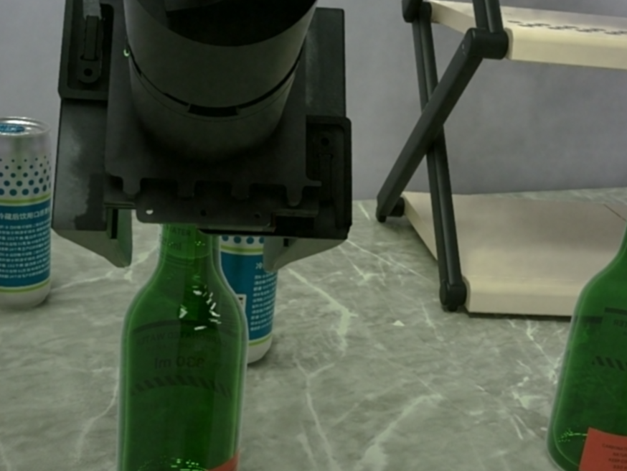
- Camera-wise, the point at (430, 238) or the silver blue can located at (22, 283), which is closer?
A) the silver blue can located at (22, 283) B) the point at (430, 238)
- A)
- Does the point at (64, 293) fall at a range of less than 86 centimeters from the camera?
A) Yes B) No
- A)
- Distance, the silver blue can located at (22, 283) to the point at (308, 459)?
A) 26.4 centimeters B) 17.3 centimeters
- A)
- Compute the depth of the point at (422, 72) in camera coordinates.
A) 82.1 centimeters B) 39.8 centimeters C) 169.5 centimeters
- A)
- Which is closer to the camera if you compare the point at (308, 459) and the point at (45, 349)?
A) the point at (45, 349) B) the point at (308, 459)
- B)
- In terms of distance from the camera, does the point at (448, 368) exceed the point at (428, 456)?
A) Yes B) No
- A)
